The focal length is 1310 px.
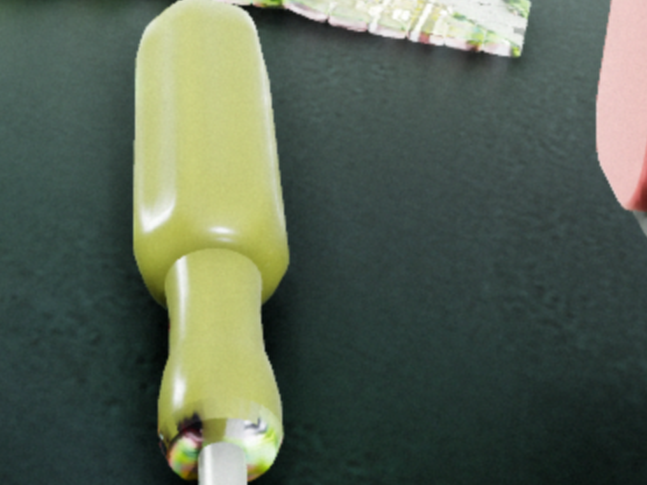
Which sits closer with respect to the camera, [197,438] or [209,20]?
[197,438]

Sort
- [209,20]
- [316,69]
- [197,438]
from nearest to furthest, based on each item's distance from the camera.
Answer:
1. [197,438]
2. [209,20]
3. [316,69]

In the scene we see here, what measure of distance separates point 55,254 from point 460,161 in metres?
0.071

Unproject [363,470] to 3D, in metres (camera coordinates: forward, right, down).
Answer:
(0.173, 0.005, 0.030)

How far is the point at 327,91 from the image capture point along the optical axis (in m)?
0.236

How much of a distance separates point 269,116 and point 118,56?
0.046 m

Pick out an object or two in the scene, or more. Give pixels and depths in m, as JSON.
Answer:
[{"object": "screwdriver", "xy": [230, 196], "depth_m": 0.178}]

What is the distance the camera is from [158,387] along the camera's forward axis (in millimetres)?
181

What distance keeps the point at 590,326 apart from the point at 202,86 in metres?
0.068

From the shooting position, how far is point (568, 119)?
236 millimetres

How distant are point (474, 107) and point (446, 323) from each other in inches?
2.18

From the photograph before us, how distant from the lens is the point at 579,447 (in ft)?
0.589

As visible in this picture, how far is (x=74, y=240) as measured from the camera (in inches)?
7.93

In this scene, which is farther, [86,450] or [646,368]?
[646,368]

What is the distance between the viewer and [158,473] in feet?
0.557

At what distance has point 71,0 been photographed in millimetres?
252

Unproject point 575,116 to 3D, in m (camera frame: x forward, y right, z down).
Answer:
(0.237, 0.045, -0.022)

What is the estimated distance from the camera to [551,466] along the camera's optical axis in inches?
6.95
